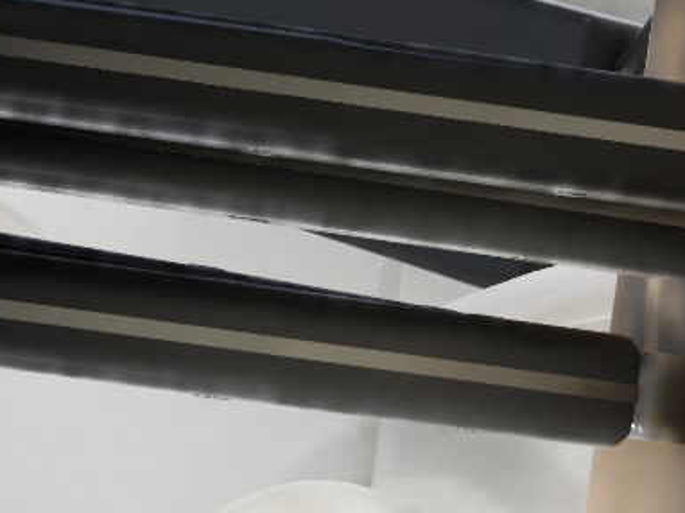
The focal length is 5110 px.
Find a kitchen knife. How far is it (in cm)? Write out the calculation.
Pixel: (275, 361)
Opposite edges: (250, 401), (266, 285)
Size in pixels = √((266 − 250)² + (401 − 285)²) = 117 px
Real size ≈ 1.3 cm
Distance from the camera = focal length × real size ÷ size in pixels = 5110 × 1.3 ÷ 117 = 56.8 cm
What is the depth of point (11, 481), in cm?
90.9
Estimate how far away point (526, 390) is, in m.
0.573
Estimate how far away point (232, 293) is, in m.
0.565
